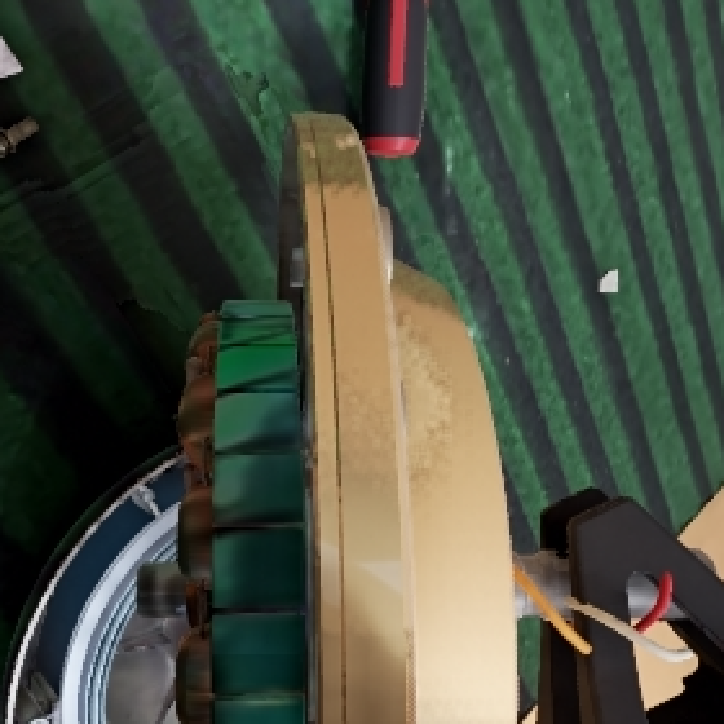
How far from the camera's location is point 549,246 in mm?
485

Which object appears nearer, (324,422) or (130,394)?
(324,422)

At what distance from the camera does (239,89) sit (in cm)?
34.3

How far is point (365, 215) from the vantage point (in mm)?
116

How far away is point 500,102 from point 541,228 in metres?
0.075

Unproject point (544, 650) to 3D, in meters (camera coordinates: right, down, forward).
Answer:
(0.043, 0.069, 0.205)

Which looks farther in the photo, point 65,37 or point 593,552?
point 65,37

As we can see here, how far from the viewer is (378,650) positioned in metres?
0.090

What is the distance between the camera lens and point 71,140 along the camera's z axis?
0.303 metres

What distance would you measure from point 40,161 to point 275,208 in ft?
0.335

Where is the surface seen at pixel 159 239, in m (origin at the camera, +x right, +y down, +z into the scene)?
(-0.080, -0.048, 0.331)

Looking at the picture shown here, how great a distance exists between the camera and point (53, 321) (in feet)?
1.014

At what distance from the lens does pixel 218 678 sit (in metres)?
0.122

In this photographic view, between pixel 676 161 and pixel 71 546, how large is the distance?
43.6cm

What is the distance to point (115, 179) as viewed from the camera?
1.036ft

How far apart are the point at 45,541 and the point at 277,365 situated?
0.217m
